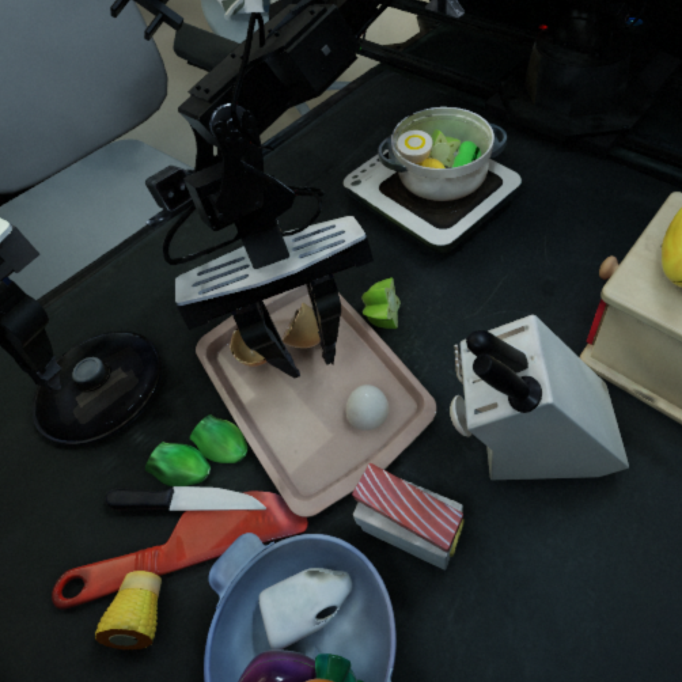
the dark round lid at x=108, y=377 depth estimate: 22.1 inches
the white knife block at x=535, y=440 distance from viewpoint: 15.5 inches
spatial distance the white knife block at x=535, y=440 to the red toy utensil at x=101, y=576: 13.6 inches
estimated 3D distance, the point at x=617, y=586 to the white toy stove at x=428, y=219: 14.6 inches
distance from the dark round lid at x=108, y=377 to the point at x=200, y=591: 8.5 inches
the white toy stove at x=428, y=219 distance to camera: 23.0 inches
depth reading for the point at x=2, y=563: 20.0 inches
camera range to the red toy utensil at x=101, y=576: 18.9 inches
